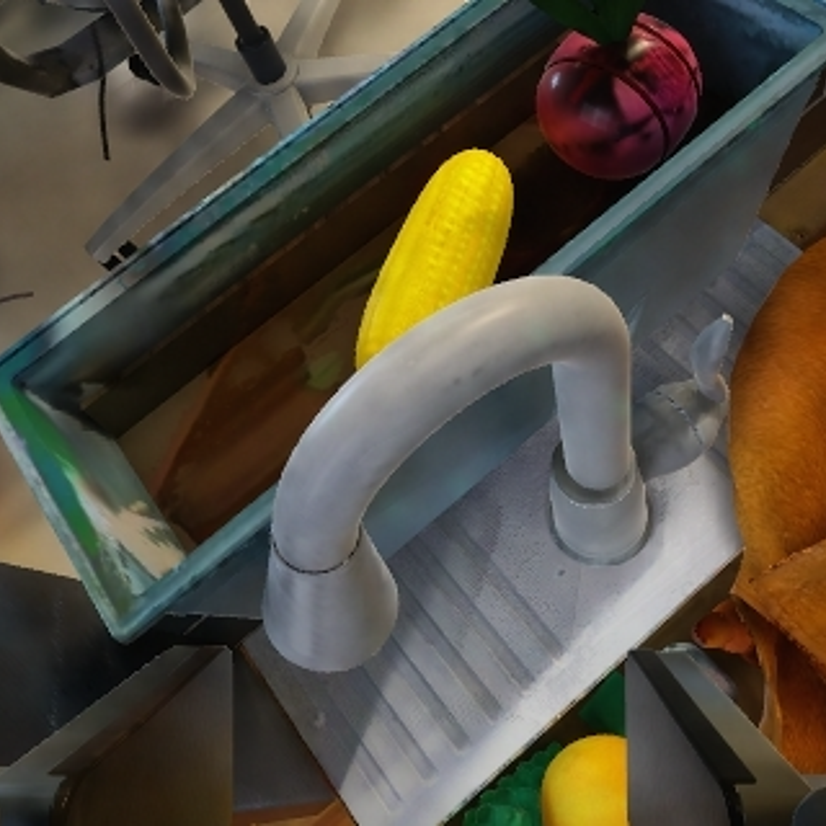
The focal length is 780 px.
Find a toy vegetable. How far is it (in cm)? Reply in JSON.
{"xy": [589, 96], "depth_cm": 23.2}
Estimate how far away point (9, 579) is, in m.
0.232
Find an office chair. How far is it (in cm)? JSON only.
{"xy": [151, 50], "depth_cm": 69.3}
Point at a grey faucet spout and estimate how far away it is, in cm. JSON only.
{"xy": [383, 419], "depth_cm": 14.8}
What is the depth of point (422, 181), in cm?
27.4
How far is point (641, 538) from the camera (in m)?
0.341
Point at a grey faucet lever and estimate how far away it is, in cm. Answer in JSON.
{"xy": [669, 434], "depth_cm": 29.7}
